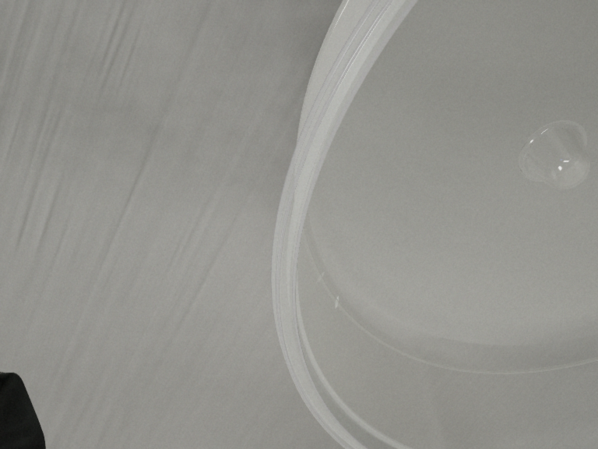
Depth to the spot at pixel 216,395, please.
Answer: 29.0 centimeters
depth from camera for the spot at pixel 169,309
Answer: 25.4 centimeters
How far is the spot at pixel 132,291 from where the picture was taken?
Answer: 24.6 centimeters
